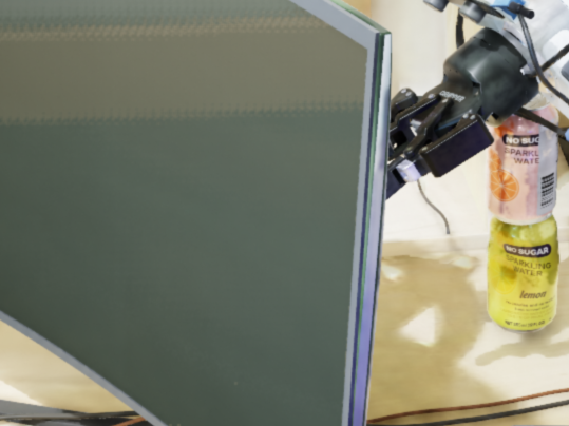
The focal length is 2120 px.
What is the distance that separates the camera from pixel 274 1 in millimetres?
1423

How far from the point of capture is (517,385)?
1.944m

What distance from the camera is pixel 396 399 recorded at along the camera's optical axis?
193.1 centimetres

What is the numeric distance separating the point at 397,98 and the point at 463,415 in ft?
0.961

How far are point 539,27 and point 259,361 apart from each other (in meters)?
0.432

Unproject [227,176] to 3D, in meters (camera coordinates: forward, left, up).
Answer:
(1.523, 0.041, 0.026)

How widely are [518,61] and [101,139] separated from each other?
0.373 m

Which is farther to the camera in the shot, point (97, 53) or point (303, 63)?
point (97, 53)

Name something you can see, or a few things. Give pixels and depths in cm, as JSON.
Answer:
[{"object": "yellow can", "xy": [536, 254], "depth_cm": 197.2}]

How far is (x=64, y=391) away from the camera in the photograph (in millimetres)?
1962

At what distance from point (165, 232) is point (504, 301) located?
500 millimetres

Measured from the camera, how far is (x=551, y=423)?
6.193ft

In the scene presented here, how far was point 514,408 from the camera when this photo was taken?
1.910 m

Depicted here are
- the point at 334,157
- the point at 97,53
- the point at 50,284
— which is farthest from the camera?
the point at 50,284

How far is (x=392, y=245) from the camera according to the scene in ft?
7.083

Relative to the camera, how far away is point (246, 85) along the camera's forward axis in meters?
1.476

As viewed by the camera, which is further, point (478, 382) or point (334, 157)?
point (478, 382)

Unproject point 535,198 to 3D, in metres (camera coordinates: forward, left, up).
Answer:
(1.940, -0.230, 0.013)
